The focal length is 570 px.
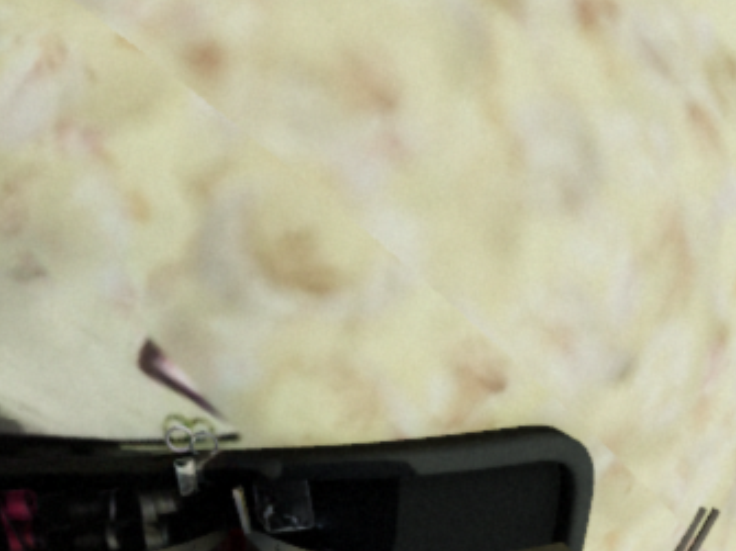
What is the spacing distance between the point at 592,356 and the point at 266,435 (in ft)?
0.451

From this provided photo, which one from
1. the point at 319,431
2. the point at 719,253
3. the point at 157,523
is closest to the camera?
the point at 157,523

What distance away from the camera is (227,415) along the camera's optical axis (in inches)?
7.82

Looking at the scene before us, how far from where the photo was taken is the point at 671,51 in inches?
9.27

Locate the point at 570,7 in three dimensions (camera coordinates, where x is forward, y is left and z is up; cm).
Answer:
(22.0, -9.2, 11.2)

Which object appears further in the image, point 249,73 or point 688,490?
point 688,490

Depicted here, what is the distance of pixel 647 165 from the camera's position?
0.234 m

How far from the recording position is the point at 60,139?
7.06 inches

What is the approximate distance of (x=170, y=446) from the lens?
19.0 centimetres

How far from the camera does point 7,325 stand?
0.180m

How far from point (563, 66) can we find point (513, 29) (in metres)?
0.027

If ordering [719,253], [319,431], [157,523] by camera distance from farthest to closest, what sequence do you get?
[719,253] → [319,431] → [157,523]

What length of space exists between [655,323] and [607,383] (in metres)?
0.036

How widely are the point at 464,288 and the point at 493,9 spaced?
4.39 inches

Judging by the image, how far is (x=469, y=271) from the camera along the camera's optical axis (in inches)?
8.47

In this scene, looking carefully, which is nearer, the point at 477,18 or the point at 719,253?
the point at 477,18

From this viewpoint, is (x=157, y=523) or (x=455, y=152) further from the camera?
(x=455, y=152)

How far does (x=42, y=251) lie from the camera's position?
0.181 m

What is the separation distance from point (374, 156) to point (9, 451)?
0.179 meters

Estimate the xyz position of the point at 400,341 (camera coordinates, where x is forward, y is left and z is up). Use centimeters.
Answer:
(21.3, -1.3, -2.4)

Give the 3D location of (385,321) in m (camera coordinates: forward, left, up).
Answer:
(0.211, -0.007, -0.017)

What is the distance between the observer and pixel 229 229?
0.196m

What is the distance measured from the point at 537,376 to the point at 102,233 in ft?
0.579
